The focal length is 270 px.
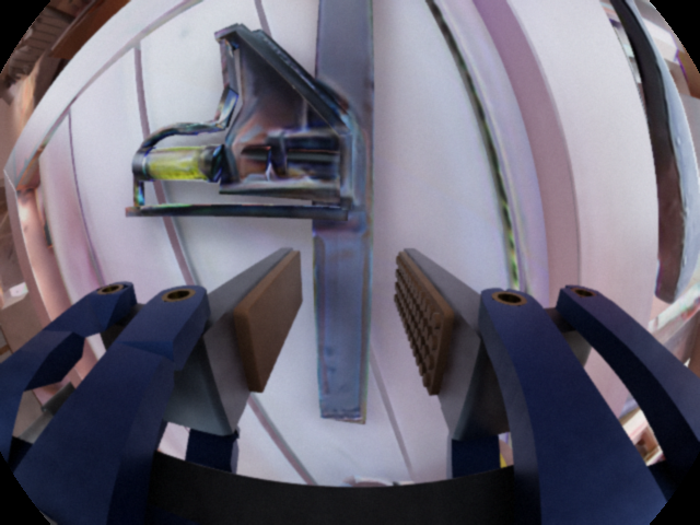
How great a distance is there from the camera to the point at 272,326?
0.206ft

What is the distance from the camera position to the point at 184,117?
102mm

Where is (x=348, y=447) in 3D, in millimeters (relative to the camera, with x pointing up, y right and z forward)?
(-118, -1, 147)

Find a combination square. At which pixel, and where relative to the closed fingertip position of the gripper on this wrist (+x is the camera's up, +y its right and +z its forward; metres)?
[282, 104], offset (0.067, -0.025, -0.008)

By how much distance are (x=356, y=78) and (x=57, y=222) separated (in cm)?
22.8

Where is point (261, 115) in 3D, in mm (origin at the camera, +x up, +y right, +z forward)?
(58, -34, 93)

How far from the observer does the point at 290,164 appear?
95 millimetres

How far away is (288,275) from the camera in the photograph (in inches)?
3.13

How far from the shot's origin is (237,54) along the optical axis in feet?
0.311

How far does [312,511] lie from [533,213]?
5.41 inches

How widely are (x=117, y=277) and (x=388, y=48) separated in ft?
0.622

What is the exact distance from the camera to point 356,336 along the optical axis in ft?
0.382

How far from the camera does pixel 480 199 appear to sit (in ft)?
0.360

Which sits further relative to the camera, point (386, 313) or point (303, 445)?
point (303, 445)

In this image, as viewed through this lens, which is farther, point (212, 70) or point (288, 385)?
point (288, 385)

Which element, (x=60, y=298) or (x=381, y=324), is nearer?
(x=381, y=324)

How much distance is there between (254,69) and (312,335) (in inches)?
4.79

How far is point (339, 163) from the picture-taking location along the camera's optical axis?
9.4cm
